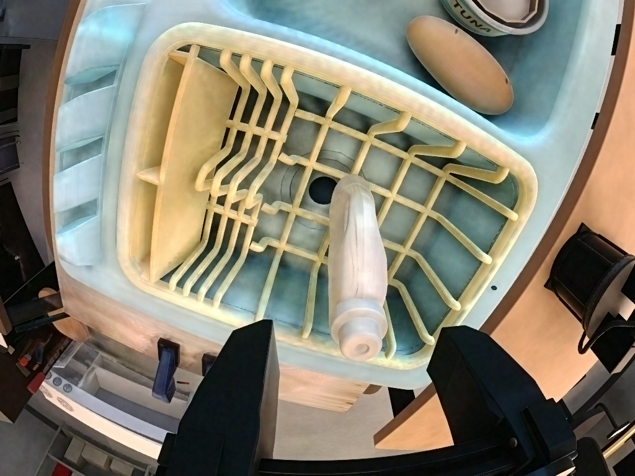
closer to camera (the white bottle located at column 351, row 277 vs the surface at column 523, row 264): The white bottle located at column 351, row 277.
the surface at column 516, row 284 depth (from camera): 0.276 meters.
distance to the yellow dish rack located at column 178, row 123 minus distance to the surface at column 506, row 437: 0.056 meters.
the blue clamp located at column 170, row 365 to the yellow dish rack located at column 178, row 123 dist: 0.252 meters.
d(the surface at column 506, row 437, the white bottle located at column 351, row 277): 0.069 meters.
